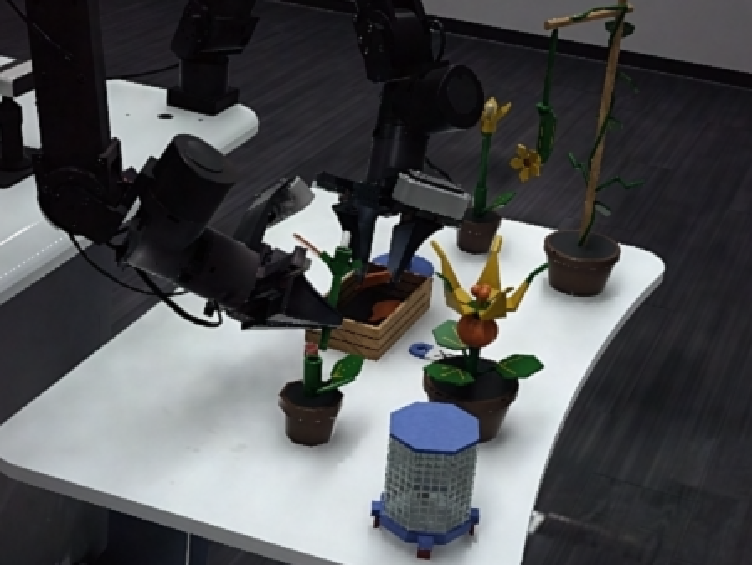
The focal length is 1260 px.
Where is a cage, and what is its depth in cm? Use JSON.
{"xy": [419, 466], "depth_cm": 93.7}
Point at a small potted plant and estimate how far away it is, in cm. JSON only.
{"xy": [322, 404], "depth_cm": 108.0}
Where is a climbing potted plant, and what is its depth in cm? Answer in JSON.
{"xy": [575, 253], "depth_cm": 137.7}
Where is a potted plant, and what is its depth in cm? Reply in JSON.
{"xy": [479, 237], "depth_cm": 146.2}
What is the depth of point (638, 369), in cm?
265.1
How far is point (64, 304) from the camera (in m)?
1.51
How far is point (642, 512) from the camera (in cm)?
220.3
